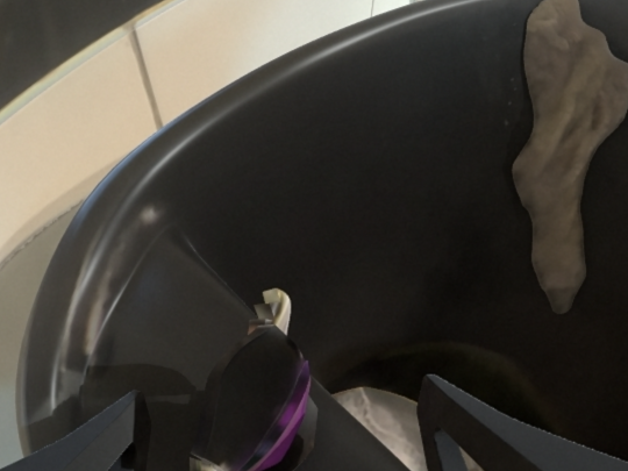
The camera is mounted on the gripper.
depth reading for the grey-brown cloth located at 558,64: 11.5 in
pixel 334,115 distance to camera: 10.1 in
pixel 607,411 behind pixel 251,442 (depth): 8.6 in
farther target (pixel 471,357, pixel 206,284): Pixel 471,357
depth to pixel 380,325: 14.4 in
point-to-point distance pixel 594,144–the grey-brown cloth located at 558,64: 2.9 in
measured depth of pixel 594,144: 12.0 in
